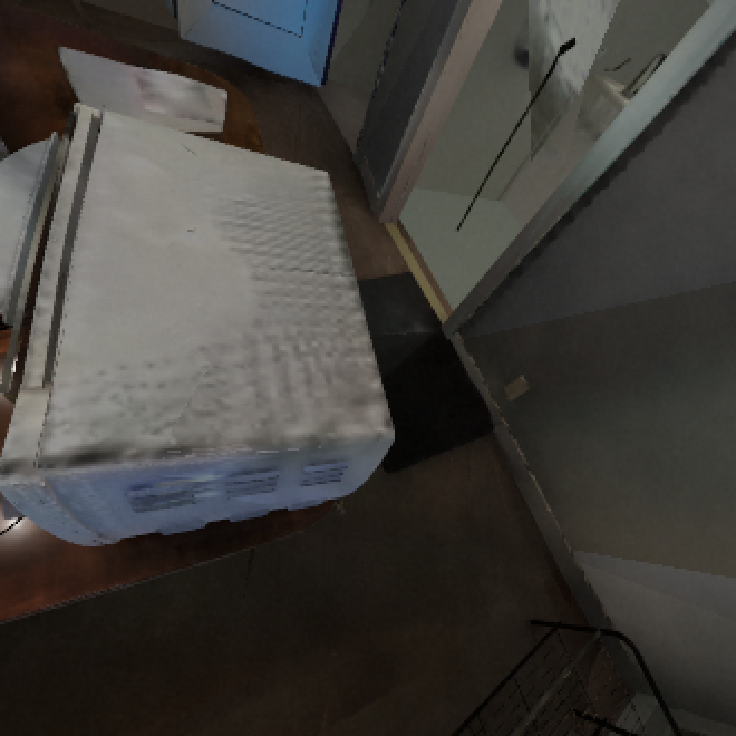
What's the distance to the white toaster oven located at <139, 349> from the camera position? 226 mm
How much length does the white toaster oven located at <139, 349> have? 371 mm
